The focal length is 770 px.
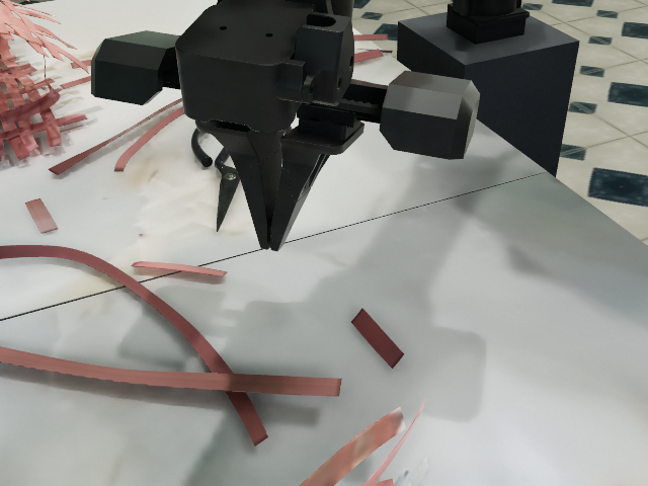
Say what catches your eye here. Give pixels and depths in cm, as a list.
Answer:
- black scissors (228,185): 56.8 cm
- long pinkish-red strip (219,379): 40.3 cm

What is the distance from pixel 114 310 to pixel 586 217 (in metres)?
0.32

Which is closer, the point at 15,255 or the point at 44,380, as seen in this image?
the point at 44,380

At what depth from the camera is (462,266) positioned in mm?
493

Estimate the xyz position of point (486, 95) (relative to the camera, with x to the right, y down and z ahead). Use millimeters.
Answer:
(167, -152, 792)

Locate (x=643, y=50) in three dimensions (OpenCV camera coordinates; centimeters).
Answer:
(83.5, -50.4, 200.8)

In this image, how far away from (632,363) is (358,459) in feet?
0.67

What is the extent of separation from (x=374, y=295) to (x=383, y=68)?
0.35m

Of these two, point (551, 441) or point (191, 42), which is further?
point (551, 441)

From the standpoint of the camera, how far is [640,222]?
1.37m

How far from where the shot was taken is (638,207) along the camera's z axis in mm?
1412

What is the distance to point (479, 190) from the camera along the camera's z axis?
1.859 feet

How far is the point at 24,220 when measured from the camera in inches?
21.66

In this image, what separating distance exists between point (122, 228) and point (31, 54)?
0.37 metres

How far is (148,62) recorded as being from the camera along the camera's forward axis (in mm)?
366

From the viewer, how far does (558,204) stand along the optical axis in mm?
550

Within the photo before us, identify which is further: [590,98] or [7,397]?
[590,98]

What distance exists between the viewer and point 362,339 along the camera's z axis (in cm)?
44.0
